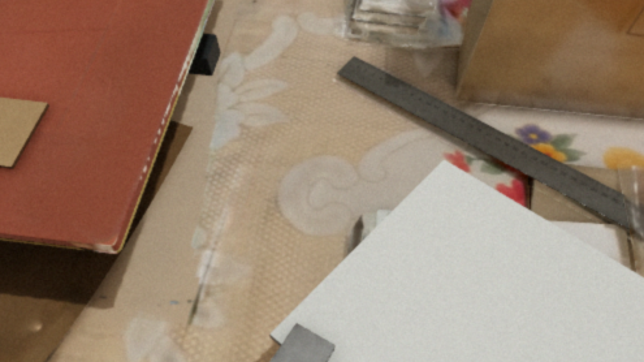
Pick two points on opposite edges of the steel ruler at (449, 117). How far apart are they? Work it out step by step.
Physical size ≈ 31.7 cm
Edges: (346, 62), (625, 211)
Size in pixels = √((625 − 346)² + (211 − 62)²) = 316 px
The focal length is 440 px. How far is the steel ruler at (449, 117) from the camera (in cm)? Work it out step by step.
Distance from the camera = focal length × physical size ÷ size in pixels = 440 × 31.7 ÷ 316 = 44.1 cm
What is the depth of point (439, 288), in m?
0.26
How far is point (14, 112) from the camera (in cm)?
34.3
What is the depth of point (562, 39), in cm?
40.3
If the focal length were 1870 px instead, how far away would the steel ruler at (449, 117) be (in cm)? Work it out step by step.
Distance from the camera = focal length × physical size ÷ size in pixels = 1870 × 31.7 ÷ 316 = 187.6 cm
